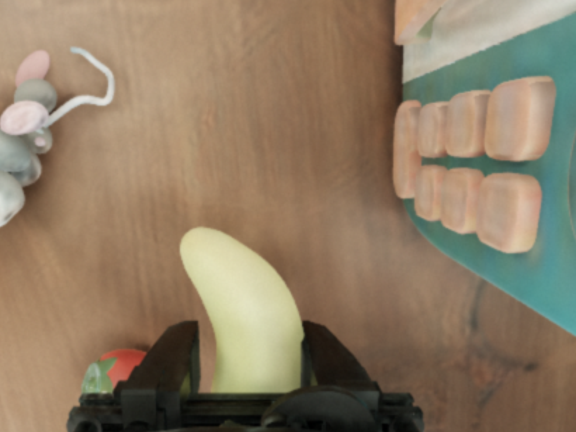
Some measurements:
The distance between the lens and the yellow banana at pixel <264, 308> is 4.9 in.
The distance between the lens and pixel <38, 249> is 7.2 in.
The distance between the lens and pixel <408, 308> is 8.0 in.
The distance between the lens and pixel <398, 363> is 8.2 in.
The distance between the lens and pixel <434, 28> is 5.7 in.
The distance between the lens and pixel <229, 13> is 6.9 in.
